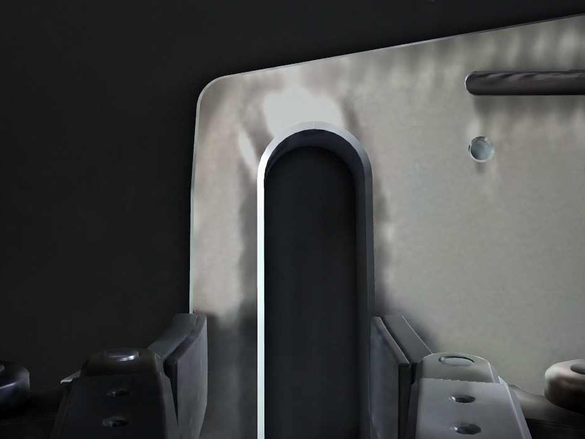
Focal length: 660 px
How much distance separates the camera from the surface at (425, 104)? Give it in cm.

16.8 cm

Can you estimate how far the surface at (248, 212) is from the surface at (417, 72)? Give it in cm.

5.6 cm

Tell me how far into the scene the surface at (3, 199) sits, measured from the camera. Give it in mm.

180 mm

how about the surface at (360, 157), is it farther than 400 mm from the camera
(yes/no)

No

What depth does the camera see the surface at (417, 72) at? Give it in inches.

6.6 in

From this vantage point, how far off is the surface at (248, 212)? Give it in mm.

162 mm

